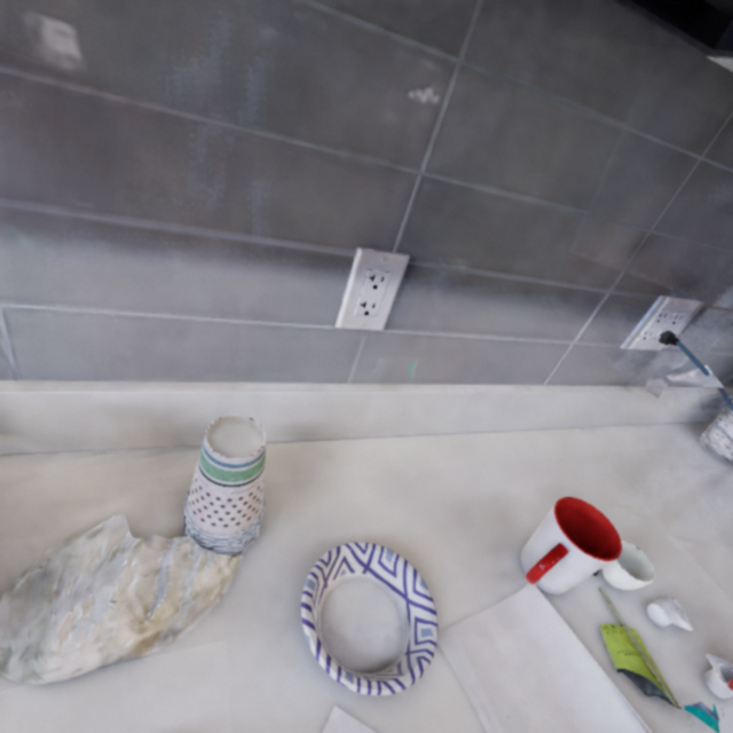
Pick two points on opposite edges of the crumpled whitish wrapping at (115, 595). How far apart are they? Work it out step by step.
Real size ≈ 13.9 cm
Edge pixels: (94, 526), (135, 657)
Size in pixels = √((135 - 94)² + (657 - 526)²) = 137 px
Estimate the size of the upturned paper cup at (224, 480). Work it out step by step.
Real size ≈ 13.2 cm
Edge pixels: (223, 536), (227, 415)
Size in pixels = √((227 - 223)² + (536 - 415)²) = 121 px
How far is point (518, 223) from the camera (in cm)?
54.8
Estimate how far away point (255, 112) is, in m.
0.382
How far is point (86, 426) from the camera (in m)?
0.522
